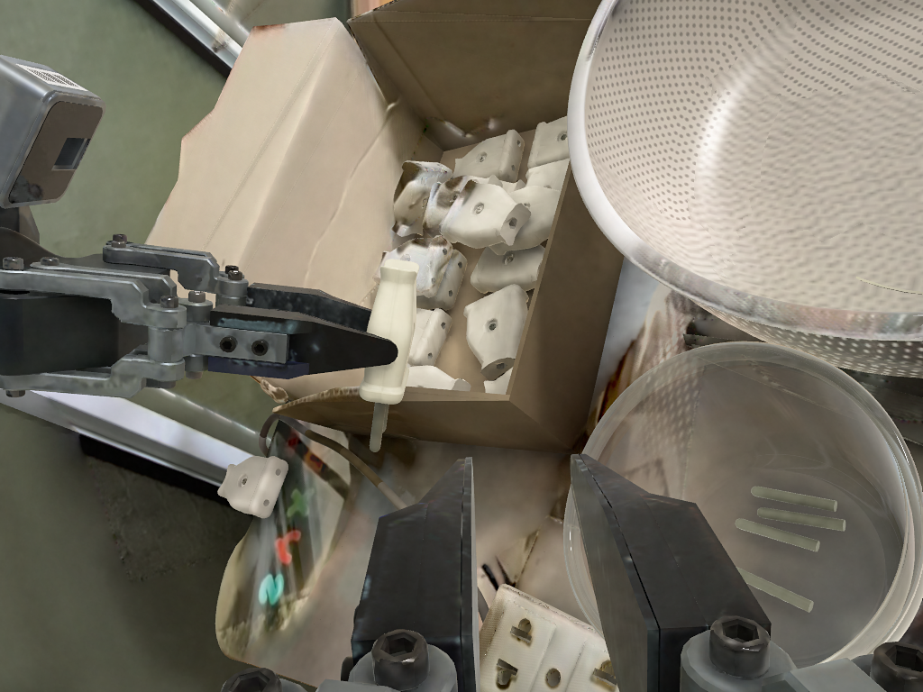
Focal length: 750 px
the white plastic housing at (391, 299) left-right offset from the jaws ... 3.5 centimetres left
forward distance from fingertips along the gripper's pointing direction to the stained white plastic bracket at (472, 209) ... 27.9 centimetres
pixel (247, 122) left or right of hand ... left
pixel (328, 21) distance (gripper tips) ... 41.9 centimetres
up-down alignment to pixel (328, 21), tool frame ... 13.0 centimetres up
